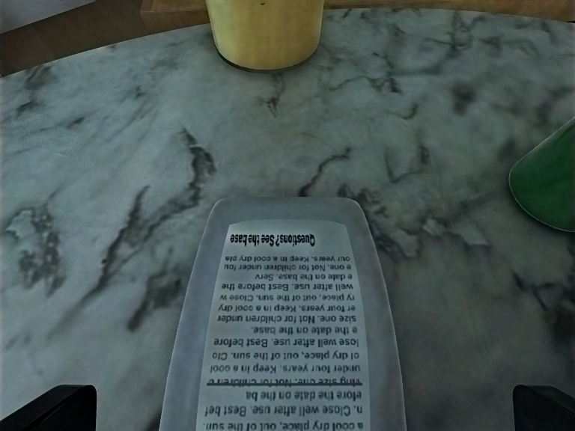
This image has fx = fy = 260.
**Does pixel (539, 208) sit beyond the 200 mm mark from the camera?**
No.

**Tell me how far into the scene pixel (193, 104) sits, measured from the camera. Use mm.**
176

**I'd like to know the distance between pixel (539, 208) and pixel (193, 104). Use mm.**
210

